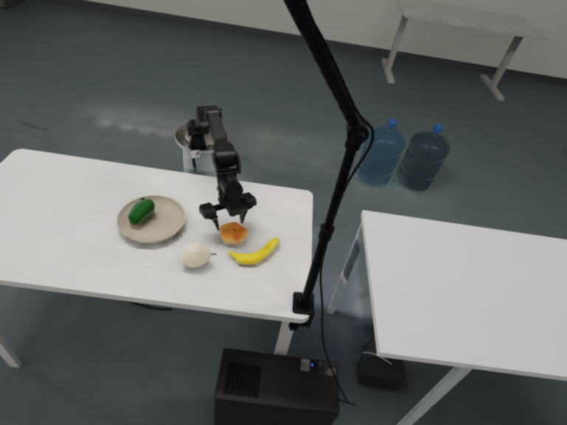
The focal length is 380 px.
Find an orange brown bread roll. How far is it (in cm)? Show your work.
Position in the image: (229, 237)
Opposite edges: (220, 233), (248, 233)
Apparent size = 248 - 220 = 28 px
True size ≈ 9.7 cm
Distance = focal length · true size / apparent size = 380 · 9.7 / 28 = 131.6 cm
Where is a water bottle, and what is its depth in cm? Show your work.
Position in the image: (424, 170)
Opposite edges: (408, 188), (440, 124)
Apparent size = √((440 - 408)² + (188 - 124)²) = 72 px
True size ≈ 51.7 cm
Distance = focal length · true size / apparent size = 380 · 51.7 / 72 = 272.9 cm
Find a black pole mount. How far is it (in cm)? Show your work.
Position in the image: (303, 307)
Opposite edges: (292, 302), (314, 304)
Apparent size = √((314 - 292)² + (304 - 302)²) = 22 px
True size ≈ 6.6 cm
Distance = focal length · true size / apparent size = 380 · 6.6 / 22 = 114.0 cm
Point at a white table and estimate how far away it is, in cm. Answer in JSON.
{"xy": [470, 313], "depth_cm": 121.4}
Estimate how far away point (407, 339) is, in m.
1.12
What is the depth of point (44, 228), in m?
1.24
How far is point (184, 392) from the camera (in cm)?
163.8
